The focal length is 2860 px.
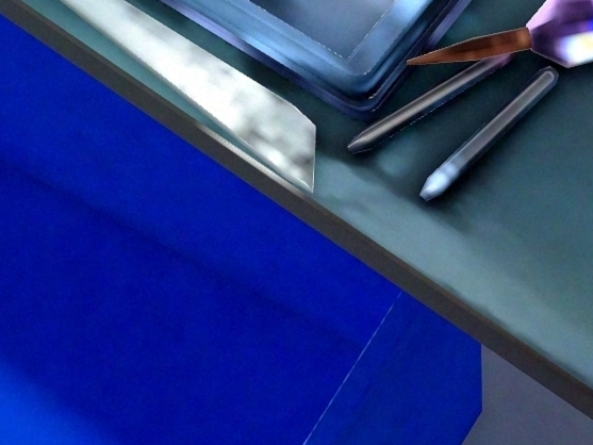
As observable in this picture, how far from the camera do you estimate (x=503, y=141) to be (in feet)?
4.122

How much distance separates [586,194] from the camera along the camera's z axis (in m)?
1.241

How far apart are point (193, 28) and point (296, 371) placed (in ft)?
2.499

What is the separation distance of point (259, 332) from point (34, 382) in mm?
165

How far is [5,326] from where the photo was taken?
2.071m

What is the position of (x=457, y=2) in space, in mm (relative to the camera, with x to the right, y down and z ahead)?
(72, -99, 1284)

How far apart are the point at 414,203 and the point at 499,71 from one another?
75 mm

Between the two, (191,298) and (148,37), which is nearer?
(148,37)

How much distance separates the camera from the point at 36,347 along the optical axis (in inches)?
81.16

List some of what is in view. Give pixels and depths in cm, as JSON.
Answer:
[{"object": "dark grey rod", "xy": [492, 130], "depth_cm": 124.8}, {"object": "dark grey pen", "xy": [404, 120], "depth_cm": 125.6}]

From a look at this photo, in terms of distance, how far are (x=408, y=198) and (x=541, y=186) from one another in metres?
0.058

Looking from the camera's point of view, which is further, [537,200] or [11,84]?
[11,84]

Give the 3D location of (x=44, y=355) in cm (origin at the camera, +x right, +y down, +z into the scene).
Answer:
(-18.1, 9.5, 205.8)

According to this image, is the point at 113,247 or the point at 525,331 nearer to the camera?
the point at 525,331

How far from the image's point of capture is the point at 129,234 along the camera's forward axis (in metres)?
2.094

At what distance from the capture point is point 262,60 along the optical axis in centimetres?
128.5

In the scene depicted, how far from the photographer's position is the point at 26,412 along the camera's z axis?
2.040 m

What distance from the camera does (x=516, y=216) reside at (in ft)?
4.067
